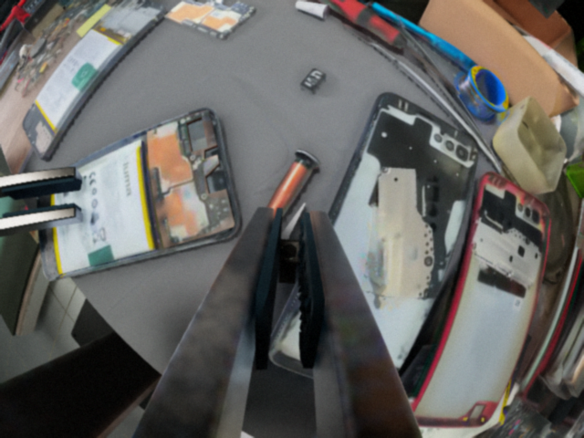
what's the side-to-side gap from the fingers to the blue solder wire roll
121 mm right
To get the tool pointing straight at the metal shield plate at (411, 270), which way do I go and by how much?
60 mm right; 27 mm down
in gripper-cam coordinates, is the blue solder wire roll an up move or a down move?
up
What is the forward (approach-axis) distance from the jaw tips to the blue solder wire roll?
57 mm
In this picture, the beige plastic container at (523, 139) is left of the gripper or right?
right
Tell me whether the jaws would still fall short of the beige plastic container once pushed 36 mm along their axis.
yes
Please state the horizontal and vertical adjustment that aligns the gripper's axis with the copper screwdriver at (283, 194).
4 mm left; 8 mm up
